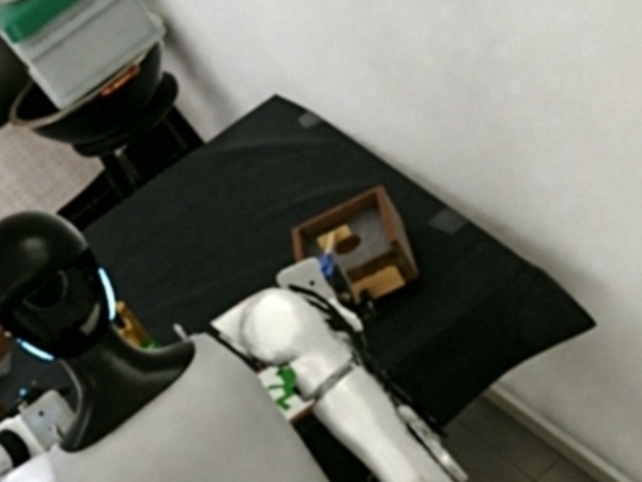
In this image, the depth of the box at (74, 65) is roughly 2.5 m.
Between the point at (344, 119) and the point at (426, 416), the lens is nearest to the point at (426, 416).
Of the two, the point at (138, 275) and the point at (580, 239), the one nearest the camera is the point at (580, 239).
In camera coordinates, the point at (480, 274) has a depth of 1.5 m.
